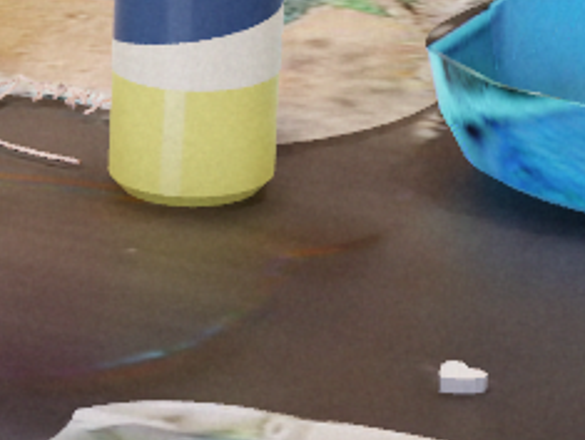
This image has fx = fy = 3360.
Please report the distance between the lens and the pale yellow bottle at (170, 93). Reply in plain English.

It's 66.7 cm away.

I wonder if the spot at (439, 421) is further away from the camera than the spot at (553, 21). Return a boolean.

false

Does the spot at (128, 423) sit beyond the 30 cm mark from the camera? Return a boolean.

true

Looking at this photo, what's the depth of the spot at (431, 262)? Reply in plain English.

64.9 cm.

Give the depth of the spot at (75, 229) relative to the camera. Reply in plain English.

Maybe 66.4 cm.

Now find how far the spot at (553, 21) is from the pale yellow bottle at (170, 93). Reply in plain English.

Somewhere around 10.2 cm.

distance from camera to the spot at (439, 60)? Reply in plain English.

It's roughly 69.1 cm from the lens.

